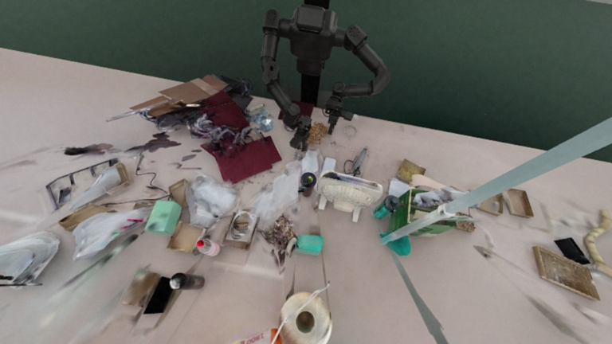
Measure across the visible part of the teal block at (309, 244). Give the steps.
Physical span ≈ 12.4 cm
Edges: (296, 242), (321, 246)
Apparent span = √((321 − 296)² + (246 − 242)²) = 25 px
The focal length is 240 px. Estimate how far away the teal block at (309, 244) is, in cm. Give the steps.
Distance from the camera = focal length × physical span / apparent span = 240 × 12.4 / 25 = 119.0 cm
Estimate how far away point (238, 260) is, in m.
1.226
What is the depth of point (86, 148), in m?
1.478
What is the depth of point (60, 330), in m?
1.062
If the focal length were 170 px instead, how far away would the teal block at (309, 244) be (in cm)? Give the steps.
Distance from the camera = focal length × physical span / apparent span = 170 × 12.4 / 25 = 84.3 cm
